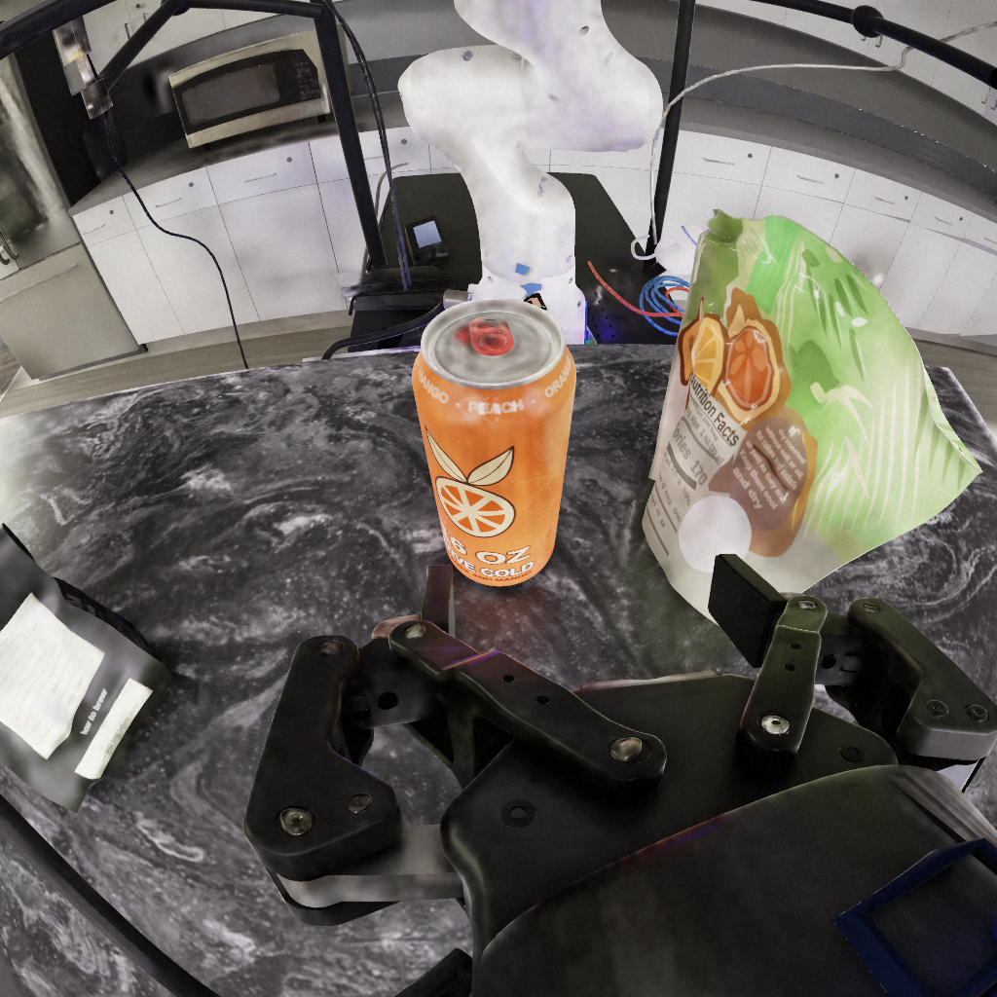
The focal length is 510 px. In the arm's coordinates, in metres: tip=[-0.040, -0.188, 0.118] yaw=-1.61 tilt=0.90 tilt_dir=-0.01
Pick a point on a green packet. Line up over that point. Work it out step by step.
Green packet: pixel (764, 472)
Spot straight below the gripper: (554, 665)
Error right in the picture ~ 0.091 m
Error up in the picture ~ 0.047 m
Picture right, in the arm's axes = (cos(yaw), sin(yaw)) = (cos(-1.61), sin(-1.61)) = (-0.039, -0.999)
Picture up, in the arm's axes = (-sin(yaw), cos(yaw)) = (0.999, -0.039)
Move = error right * picture right + error up * picture up = 0.091 * (-0.039, -0.999) + 0.047 * (0.999, -0.039) = (0.043, -0.093) m
Target = tip + move = (-0.040, -0.188) + (0.043, -0.093) = (0.003, -0.281) m
Distance to move = sqrt(0.043**2 + (-0.093)**2) = 0.102 m
Lined up already (within 0.02 m)? 0.102 >= 0.02, so no
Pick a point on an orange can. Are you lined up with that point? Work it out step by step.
Orange can: pixel (497, 529)
Spot straight below the gripper: (554, 665)
Error right in the picture ~ -0.029 m
Error up in the picture ~ 0.047 m
Picture right, in the arm's axes = (cos(yaw), sin(yaw)) = (cos(-1.61), sin(-1.61)) = (-0.039, -0.999)
Picture up, in the arm's axes = (-sin(yaw), cos(yaw)) = (0.999, -0.039)
Move = error right * picture right + error up * picture up = -0.029 * (-0.039, -0.999) + 0.047 * (0.999, -0.039) = (0.048, 0.027) m
Target = tip + move = (-0.040, -0.188) + (0.048, 0.027) = (0.008, -0.161) m
Distance to move = sqrt(0.048**2 + 0.027**2) = 0.055 m
Lined up (within 0.02 m)? 0.055 >= 0.02, so no
